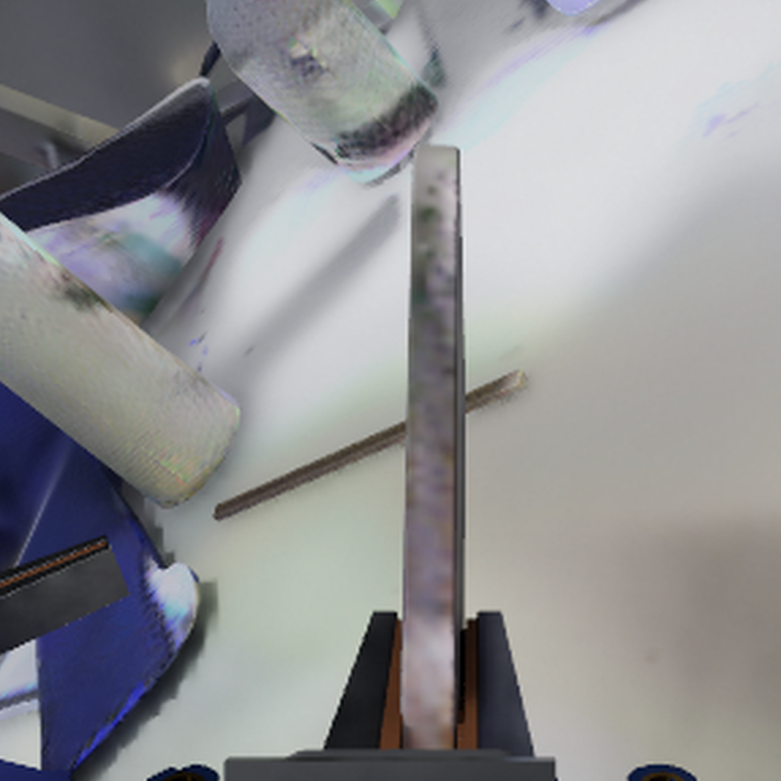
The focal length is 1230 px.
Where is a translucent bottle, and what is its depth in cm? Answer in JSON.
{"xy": [292, 34], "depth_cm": 72.2}
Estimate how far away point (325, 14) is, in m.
0.73
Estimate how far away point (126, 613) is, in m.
0.64
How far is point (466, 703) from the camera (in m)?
0.19
